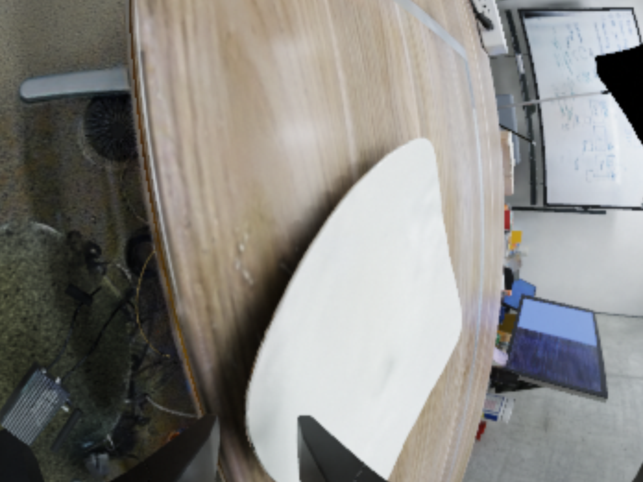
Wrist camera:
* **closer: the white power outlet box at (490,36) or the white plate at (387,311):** white plate
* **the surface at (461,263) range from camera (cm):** 38.2
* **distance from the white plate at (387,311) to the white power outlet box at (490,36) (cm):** 61.7
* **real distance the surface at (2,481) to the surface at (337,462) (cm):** 90.5
